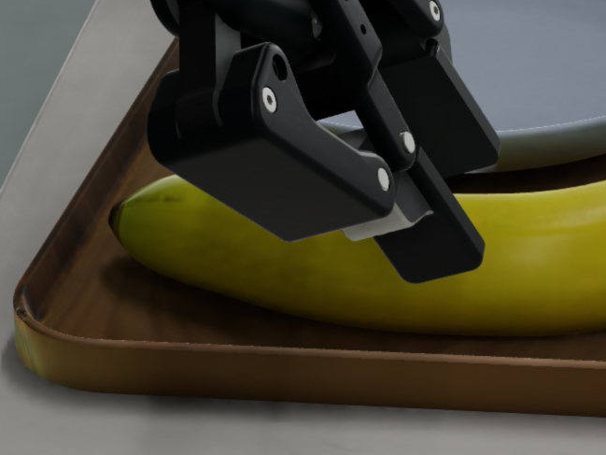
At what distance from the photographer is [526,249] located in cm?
68.5

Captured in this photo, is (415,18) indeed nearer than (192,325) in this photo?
Yes

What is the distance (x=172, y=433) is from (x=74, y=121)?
214mm

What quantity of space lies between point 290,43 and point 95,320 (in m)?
0.21

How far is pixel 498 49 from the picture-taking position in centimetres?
86.8

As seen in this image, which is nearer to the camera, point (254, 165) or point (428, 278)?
point (254, 165)

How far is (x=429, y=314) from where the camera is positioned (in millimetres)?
694

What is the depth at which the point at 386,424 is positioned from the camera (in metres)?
0.68

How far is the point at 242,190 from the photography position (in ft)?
1.73

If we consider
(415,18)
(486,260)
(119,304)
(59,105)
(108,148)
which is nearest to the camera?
(415,18)

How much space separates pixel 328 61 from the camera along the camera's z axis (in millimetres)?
547

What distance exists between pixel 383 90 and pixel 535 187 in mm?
236

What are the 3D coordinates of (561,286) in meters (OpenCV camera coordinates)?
(0.071, 0.016, 0.685)

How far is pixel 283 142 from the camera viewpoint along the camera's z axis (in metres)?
0.51

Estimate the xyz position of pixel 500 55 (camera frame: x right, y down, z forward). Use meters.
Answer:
(0.069, -0.060, 0.864)

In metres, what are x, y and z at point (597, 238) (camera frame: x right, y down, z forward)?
(0.081, 0.003, 0.687)

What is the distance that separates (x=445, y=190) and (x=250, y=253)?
14.2cm

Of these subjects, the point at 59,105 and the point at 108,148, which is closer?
the point at 108,148

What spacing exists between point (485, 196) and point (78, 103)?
0.735 feet

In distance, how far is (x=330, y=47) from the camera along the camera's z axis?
0.55 metres

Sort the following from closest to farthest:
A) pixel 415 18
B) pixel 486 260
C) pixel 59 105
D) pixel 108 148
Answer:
pixel 415 18 → pixel 486 260 → pixel 108 148 → pixel 59 105

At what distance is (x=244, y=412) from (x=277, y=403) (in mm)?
10

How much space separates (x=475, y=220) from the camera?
69.1 cm
